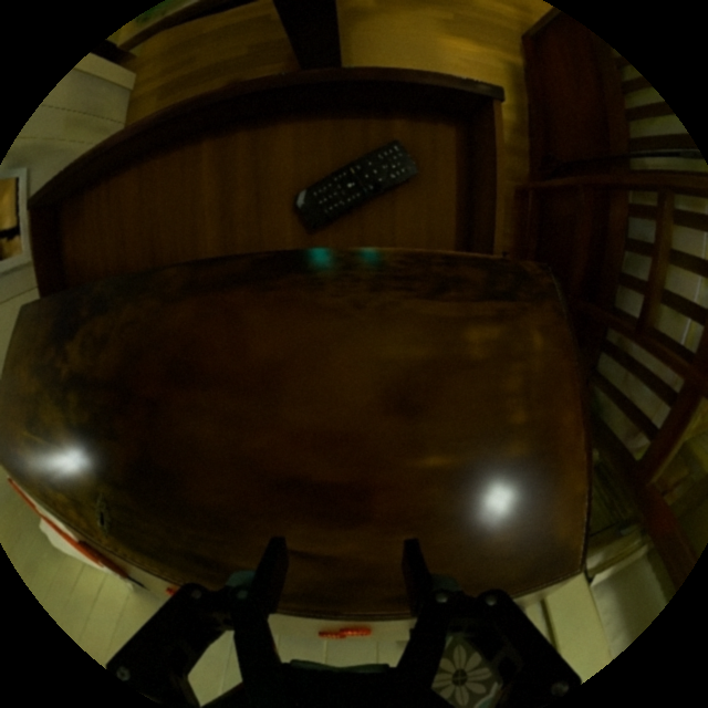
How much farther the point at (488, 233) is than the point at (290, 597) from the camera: 14.1 centimetres.
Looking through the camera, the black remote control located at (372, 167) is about 29.6 centimetres away.
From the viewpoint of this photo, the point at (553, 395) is 20.4 centimetres away.
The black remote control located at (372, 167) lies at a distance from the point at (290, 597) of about 46.0 centimetres.
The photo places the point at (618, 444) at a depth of 47.5 centimetres.
